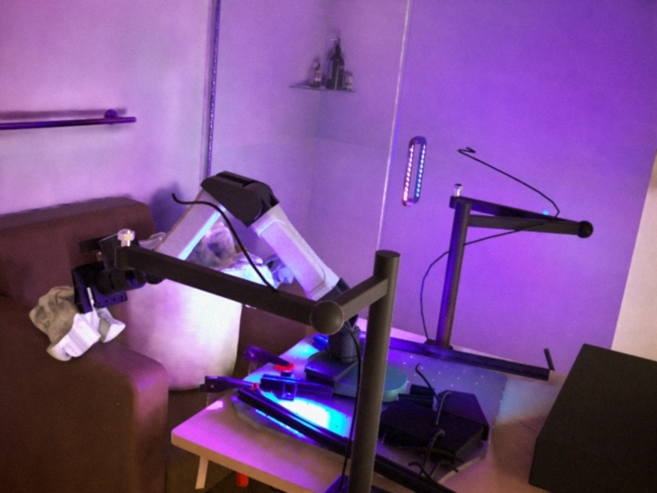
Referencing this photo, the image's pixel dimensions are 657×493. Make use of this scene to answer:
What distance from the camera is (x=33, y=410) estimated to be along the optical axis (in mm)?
1656

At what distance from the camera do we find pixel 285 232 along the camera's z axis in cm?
135.2

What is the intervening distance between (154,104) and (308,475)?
1.587 m

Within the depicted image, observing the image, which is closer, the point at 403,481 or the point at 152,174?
the point at 403,481

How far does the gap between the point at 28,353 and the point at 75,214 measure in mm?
535

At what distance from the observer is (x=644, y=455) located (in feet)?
3.560

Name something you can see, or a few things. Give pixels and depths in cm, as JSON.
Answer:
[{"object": "long thin bar", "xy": [110, 113], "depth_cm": 218.9}, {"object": "dark angular block", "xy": [469, 405], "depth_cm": 128.3}]

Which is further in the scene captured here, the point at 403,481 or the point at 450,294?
the point at 450,294

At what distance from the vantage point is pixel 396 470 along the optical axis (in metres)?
1.090

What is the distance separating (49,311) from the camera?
5.135 ft

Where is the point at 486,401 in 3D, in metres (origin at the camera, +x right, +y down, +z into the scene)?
(0.309, 0.304, 1.382)

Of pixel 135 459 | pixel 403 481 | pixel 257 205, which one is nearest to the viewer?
pixel 403 481

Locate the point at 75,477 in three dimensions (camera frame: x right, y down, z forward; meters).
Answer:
(-0.582, 0.530, 1.619)

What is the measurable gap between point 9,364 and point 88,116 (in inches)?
32.02

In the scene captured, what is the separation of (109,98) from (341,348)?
125.4 cm

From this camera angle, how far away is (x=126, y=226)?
7.066 feet

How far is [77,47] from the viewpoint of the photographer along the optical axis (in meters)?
2.039

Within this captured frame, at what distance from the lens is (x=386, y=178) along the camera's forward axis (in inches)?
87.68
